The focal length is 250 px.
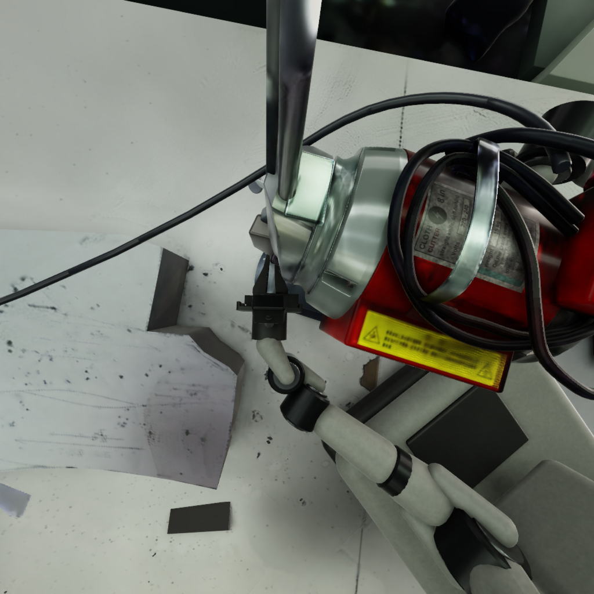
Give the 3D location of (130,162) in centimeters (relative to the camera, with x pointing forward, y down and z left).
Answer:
(62.9, -33.2, 41.2)

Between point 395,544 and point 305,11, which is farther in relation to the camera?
point 395,544

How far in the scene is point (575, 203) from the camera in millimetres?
166

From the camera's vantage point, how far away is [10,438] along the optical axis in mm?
461

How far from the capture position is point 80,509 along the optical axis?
600 millimetres

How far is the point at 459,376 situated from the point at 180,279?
0.586 m

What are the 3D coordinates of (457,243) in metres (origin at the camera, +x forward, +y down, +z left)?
(0.155, -0.033, -0.098)

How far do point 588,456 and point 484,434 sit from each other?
0.237 meters

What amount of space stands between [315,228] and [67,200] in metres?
0.741

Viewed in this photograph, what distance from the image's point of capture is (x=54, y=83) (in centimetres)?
61.8

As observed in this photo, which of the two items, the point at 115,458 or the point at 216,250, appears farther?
the point at 216,250

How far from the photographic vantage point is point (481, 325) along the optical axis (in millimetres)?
159

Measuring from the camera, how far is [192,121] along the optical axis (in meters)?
0.646

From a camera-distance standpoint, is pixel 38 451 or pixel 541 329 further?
pixel 38 451

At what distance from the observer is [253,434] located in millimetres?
640

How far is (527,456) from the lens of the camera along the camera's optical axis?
496 millimetres

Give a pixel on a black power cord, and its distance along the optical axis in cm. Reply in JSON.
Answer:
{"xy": [503, 108], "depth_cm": 15.3}

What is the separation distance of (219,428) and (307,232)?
467 millimetres
